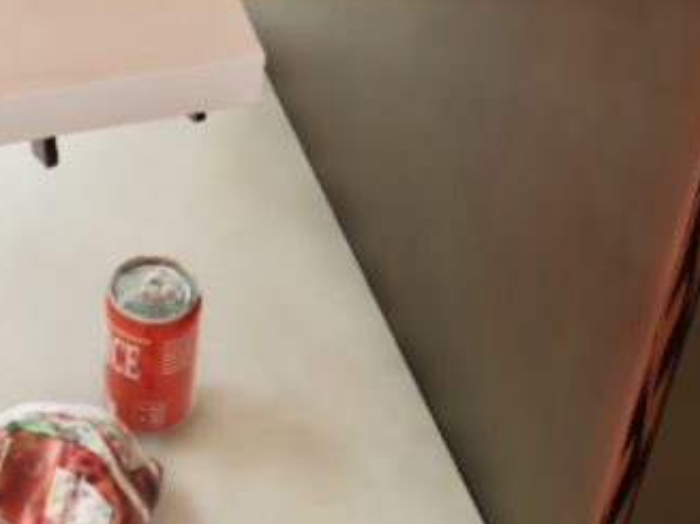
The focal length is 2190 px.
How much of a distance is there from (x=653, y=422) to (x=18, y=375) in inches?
17.46

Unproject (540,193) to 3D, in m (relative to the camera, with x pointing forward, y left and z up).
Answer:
(1.154, -0.100, 0.036)

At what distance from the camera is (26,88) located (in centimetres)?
80.5

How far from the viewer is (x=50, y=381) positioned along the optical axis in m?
1.36

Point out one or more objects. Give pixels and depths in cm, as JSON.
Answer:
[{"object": "juice can", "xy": [165, 390], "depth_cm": 131.2}]

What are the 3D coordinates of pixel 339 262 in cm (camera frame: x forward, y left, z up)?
(146.3, 0.7, 0.0)

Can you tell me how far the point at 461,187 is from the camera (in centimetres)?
126.1

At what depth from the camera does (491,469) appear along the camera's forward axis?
129.9 cm

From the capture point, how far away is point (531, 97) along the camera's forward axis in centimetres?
114.1

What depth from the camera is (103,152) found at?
1.51 metres

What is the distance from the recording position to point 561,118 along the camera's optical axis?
1110 mm

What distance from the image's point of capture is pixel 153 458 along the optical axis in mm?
1313
